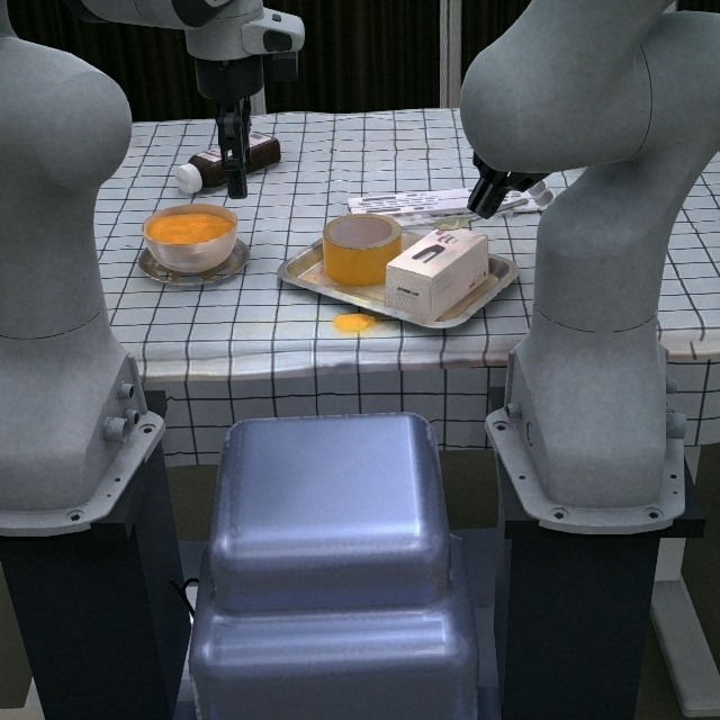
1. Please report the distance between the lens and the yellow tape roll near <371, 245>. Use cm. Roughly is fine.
133 cm
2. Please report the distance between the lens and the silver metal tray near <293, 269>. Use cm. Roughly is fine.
138 cm
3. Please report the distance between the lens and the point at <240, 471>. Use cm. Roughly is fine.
102 cm
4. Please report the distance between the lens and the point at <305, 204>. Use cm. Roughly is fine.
156 cm
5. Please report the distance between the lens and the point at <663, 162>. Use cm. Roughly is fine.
90 cm
